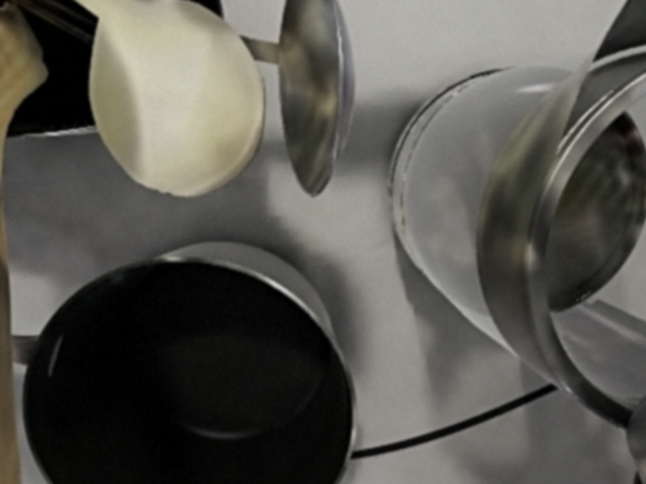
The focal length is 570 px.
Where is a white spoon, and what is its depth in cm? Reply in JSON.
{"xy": [162, 80], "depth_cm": 22.3}
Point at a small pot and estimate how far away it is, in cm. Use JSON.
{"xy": [215, 416], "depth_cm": 41.6}
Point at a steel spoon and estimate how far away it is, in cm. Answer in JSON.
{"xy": [323, 134], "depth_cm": 18.3}
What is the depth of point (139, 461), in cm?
36.5
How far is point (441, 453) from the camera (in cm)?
43.8
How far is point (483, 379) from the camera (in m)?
0.426
